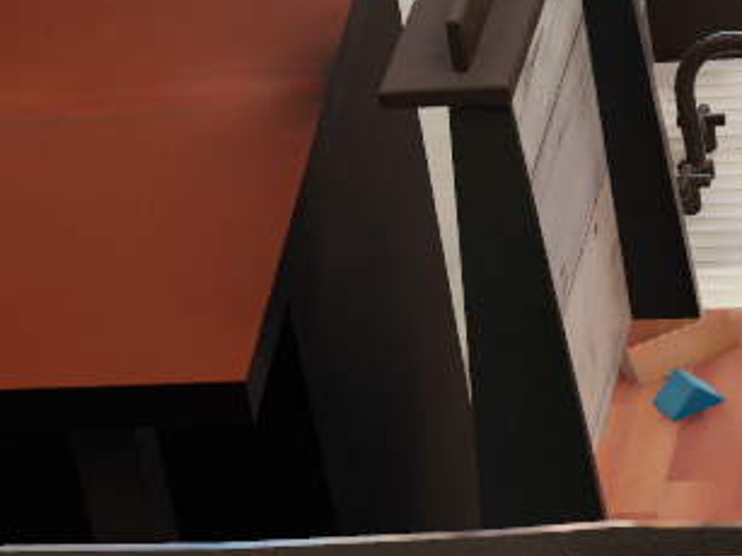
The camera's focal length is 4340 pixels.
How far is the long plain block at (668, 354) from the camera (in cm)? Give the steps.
True span ≈ 7.7 cm
Endpoints: (625, 372), (733, 328)
Span in pixels = √((733 − 625)² + (372 − 328)²) = 117 px
Depth = focal length × true span / span in pixels = 4340 × 7.7 / 117 = 285.6 cm
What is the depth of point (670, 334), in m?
2.782
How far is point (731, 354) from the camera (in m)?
2.793
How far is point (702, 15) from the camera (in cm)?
312.5
